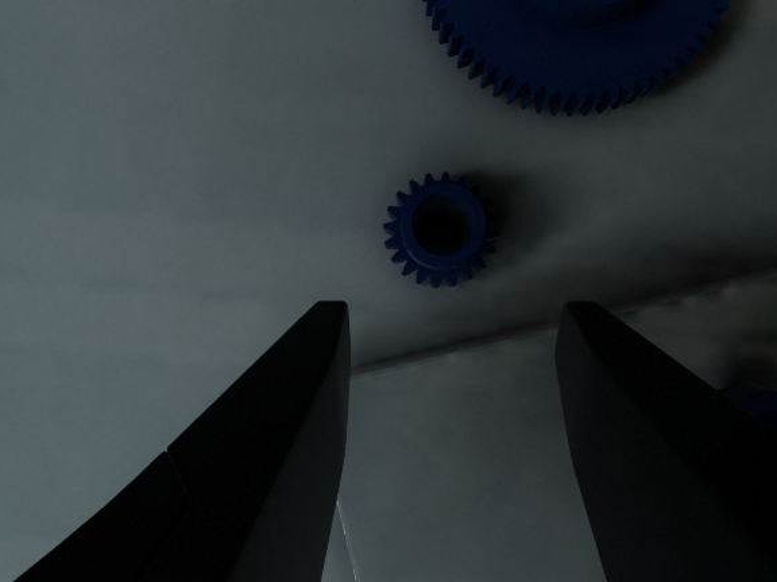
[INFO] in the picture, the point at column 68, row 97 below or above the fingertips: above
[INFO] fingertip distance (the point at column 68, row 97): 9.9 cm
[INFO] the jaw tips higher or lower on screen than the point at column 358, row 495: higher
